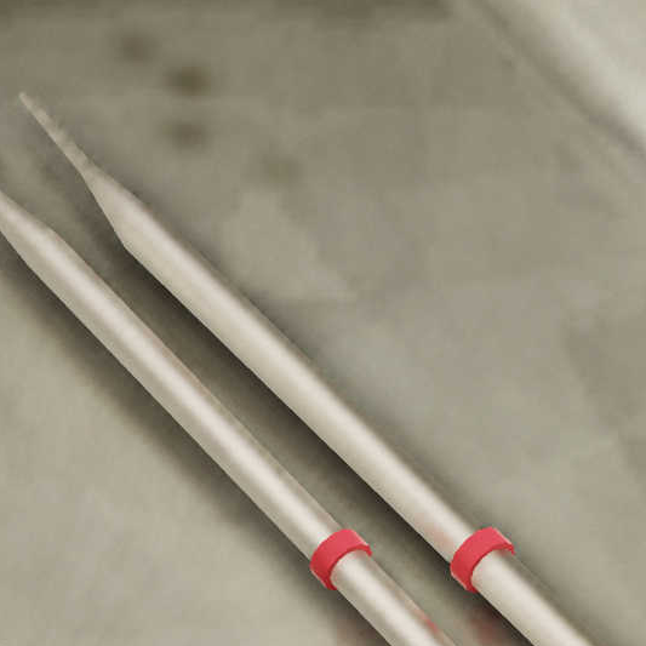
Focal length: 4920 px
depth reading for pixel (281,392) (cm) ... 57.3
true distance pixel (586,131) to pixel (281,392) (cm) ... 6.3
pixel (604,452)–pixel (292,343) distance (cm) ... 3.9
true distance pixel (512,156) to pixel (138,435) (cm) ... 6.4
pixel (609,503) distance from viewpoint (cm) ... 57.2
